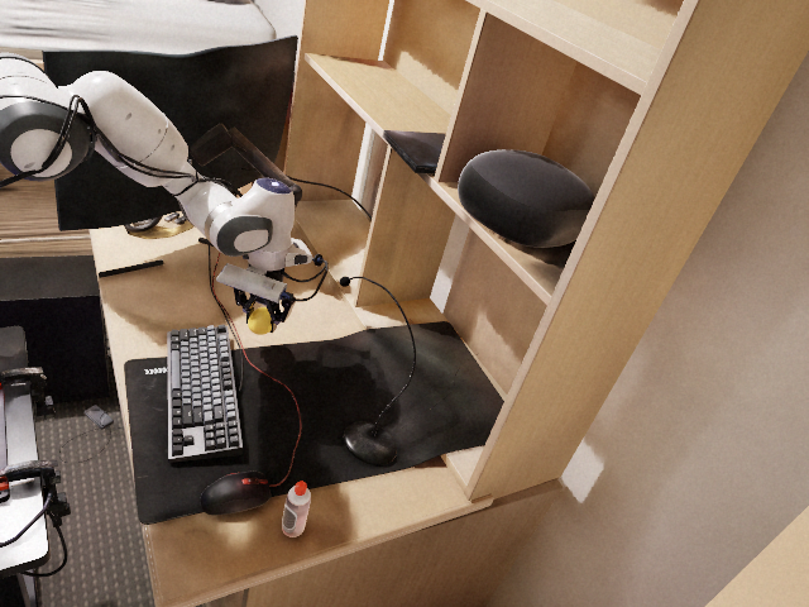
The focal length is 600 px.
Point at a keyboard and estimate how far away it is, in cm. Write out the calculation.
Location: (209, 385)
Endpoints: (168, 396), (234, 389)
Apparent size = √((234 − 168)² + (396 − 389)²) = 66 px
Actual size ≈ 13.0 cm
Distance = focal length × actual size ÷ apparent size = 600 × 13.0 ÷ 66 = 118.2 cm
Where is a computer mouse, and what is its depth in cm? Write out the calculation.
Location: (216, 502)
Endpoints: (199, 501), (269, 484)
Apparent size = √((269 − 199)² + (501 − 484)²) = 72 px
Actual size ≈ 12.0 cm
Distance = focal length × actual size ÷ apparent size = 600 × 12.0 ÷ 72 = 100.0 cm
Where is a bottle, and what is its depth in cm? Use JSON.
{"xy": [298, 512], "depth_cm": 99.2}
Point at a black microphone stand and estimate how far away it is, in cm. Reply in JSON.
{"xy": [376, 443], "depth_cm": 122.1}
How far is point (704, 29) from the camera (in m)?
0.70
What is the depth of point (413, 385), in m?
1.37
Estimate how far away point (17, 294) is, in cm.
177.5
